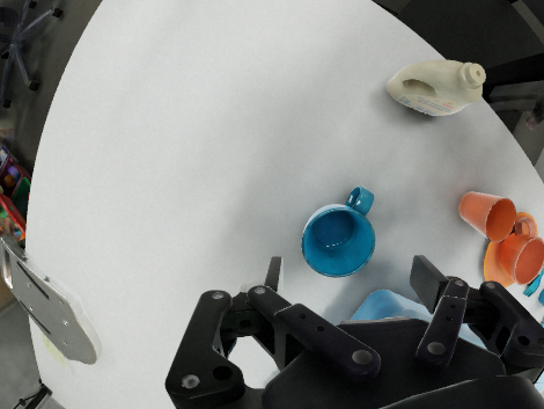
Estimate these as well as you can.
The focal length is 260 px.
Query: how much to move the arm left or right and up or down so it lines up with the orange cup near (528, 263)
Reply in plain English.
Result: That's 9.8 inches to the right and 1.7 inches down.
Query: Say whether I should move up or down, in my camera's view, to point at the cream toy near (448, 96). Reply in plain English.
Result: Go up to aim at the cream toy near (448, 96).
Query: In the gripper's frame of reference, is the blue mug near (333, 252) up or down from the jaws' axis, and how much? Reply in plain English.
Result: For the arm to point straight at the blue mug near (333, 252), its up/down shift in gripper coordinates is 0.9 inches down.
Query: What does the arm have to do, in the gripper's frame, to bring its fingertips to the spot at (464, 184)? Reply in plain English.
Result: I'd say 5.4 inches to the right, 1.7 inches up and 2.9 inches forward.
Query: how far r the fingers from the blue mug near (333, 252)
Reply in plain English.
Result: It measures 2.7 inches.
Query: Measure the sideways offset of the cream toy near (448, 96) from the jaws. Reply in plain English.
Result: It comes to 2.8 inches to the right.
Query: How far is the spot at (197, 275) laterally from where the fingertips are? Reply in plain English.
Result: Around 5.5 inches to the left.
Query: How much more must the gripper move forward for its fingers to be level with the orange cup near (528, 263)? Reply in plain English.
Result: Around 1.9 inches forward.
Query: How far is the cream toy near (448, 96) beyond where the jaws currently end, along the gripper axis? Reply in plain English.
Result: 0.3 inches or so.
